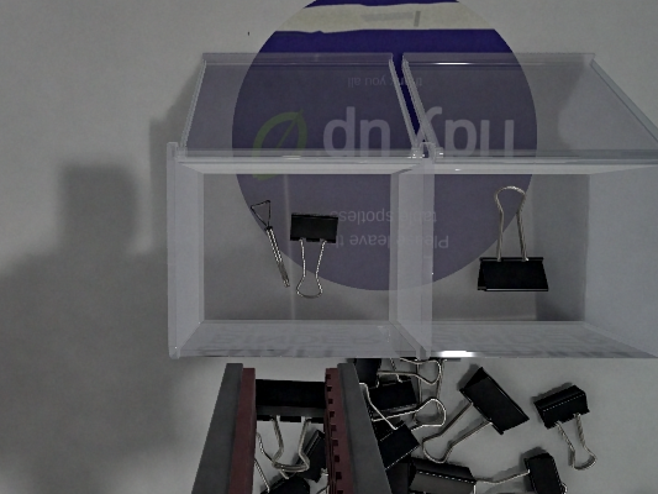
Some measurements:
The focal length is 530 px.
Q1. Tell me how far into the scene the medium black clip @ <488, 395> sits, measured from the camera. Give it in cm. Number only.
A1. 22.6

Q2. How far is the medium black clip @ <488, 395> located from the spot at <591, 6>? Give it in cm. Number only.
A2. 16.5

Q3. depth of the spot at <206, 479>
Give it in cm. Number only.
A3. 10.0

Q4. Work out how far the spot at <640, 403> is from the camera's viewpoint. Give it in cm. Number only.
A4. 23.9

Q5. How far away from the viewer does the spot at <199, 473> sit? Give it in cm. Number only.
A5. 10.2

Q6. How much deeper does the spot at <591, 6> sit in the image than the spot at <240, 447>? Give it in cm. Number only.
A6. 11.7

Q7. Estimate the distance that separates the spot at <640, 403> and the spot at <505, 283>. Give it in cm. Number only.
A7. 8.3

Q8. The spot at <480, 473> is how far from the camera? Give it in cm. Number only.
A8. 23.7

